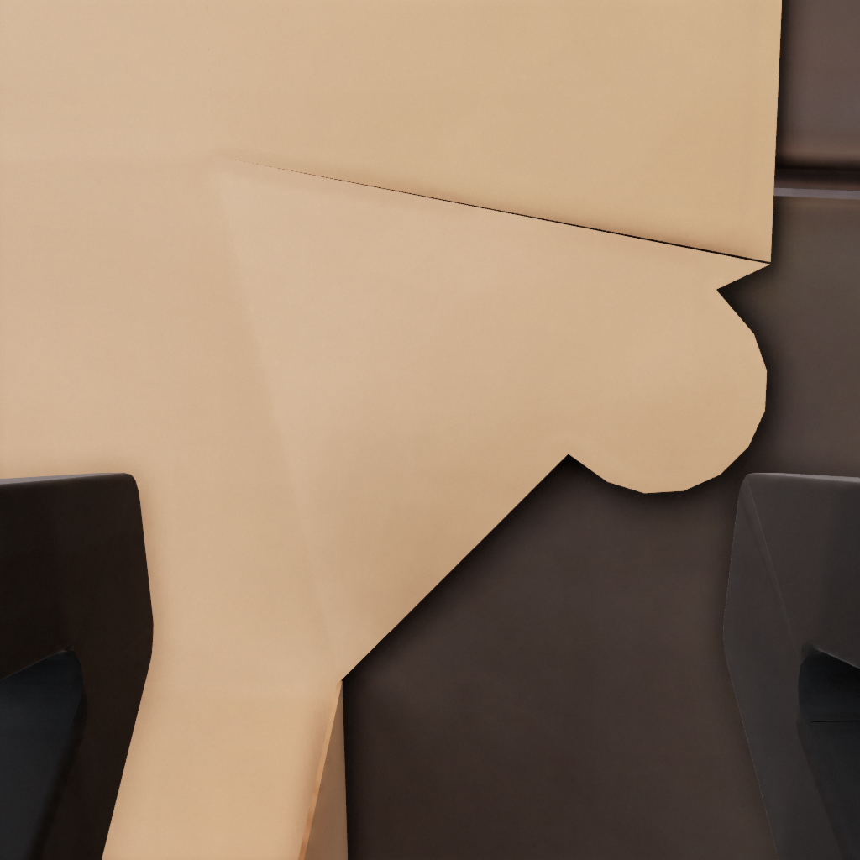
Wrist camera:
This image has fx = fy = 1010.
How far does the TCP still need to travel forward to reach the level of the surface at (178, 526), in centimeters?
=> 1.9 centimeters
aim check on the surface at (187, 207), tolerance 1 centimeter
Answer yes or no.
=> No
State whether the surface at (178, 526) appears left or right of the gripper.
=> Left
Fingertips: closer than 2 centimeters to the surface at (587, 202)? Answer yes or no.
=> No
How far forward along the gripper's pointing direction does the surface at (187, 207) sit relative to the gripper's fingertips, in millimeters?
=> 25 millimeters
